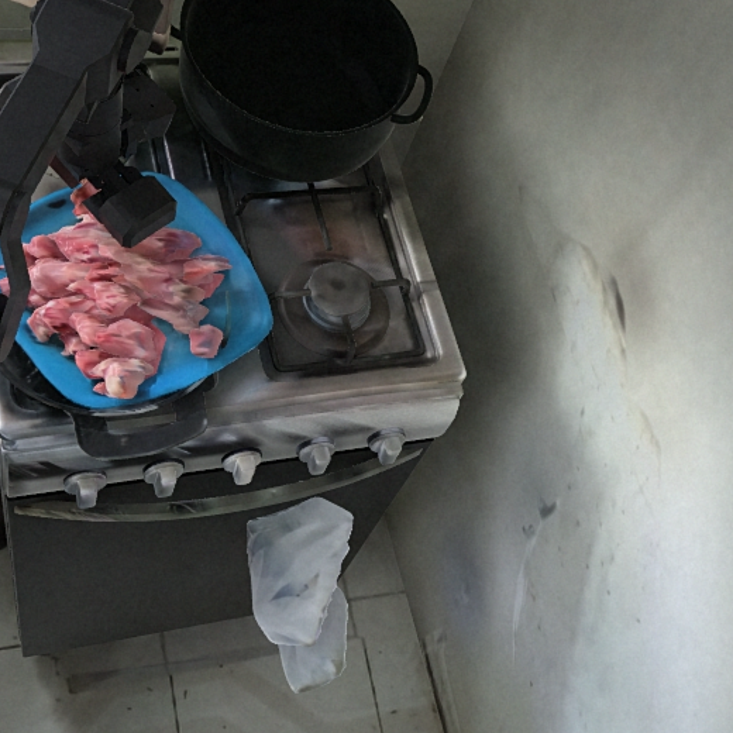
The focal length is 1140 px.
**Please report the distance between the lens and pixel [258, 432].**
about 119 centimeters

**Along the camera's depth axis, how much farther is the burner cap @ [344, 282] than pixel [81, 151]?**
about 26 centimeters

**Where along the depth axis is the black pan @ [102, 447], counting from the camera?**
about 108 centimeters

**What is the direct line distance between the black pan @ [102, 447] and the black pot @ [255, 34]?**
about 57 centimeters

**Distance from pixel [237, 141] to the burner cap @ [344, 282]?**
about 19 centimeters

**What is the depth value of pixel [406, 255]?**
about 131 centimeters

**Less than 200 centimeters from the camera: is that where the black pot @ [255, 34] is?**
yes

